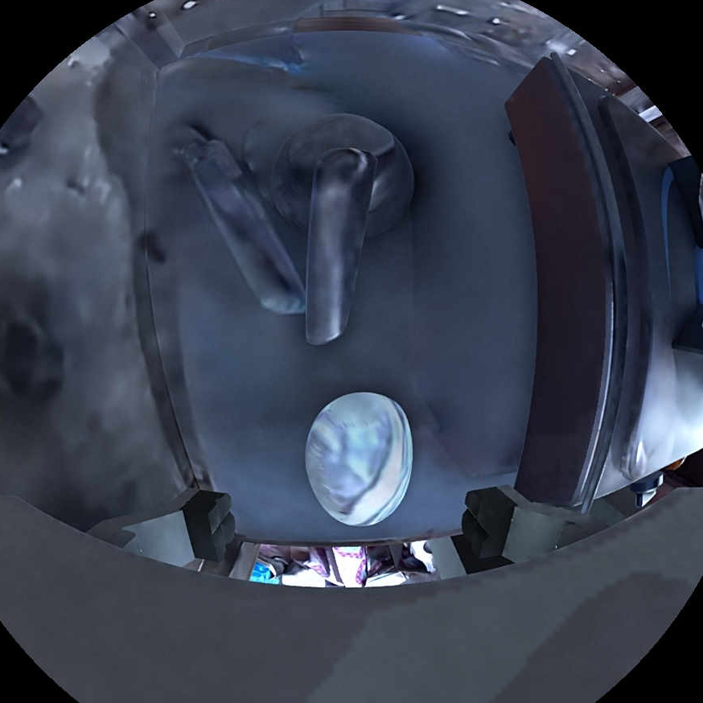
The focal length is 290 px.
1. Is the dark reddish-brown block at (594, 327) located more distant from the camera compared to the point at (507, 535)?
yes
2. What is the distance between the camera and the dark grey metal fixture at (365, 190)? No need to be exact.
11 cm
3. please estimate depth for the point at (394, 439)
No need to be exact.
19 cm
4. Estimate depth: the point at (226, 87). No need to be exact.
18 cm
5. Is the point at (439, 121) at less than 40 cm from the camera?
yes
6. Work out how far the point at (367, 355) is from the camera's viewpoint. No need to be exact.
21 cm
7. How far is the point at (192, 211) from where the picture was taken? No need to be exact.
19 cm
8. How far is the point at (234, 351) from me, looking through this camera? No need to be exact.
21 cm
